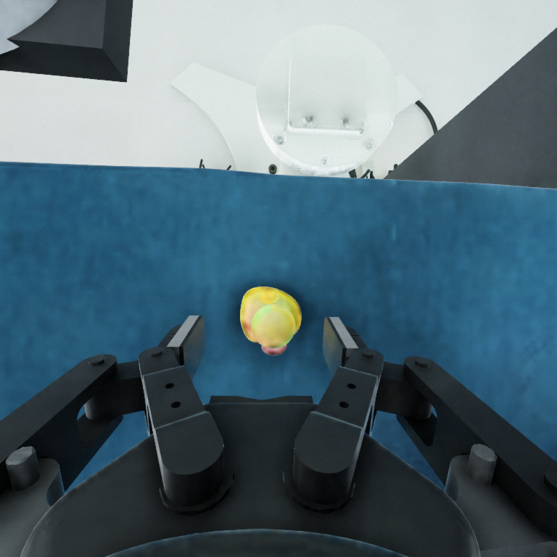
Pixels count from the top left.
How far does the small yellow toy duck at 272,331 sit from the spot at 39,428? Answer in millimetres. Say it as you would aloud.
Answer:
Ninety-four millimetres.
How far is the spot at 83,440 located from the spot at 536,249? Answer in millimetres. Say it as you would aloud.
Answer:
Two hundred sixty-four millimetres.
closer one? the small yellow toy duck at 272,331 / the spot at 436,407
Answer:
The spot at 436,407.
